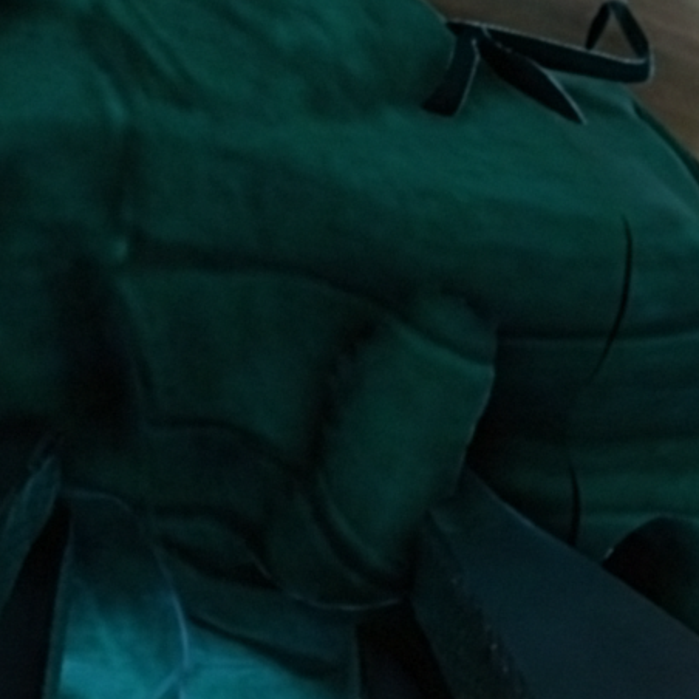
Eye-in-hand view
[INFO] d(the surface at column 610, row 339, the surface at column 62, row 170): 5.3 cm
[INFO] d(the surface at column 654, row 203, the surface at column 297, row 243): 3.5 cm
[INFO] the surface at column 331, row 204 range from camera: 6.8 cm
[INFO] the surface at column 245, row 109 distance from viewpoint: 6.8 cm
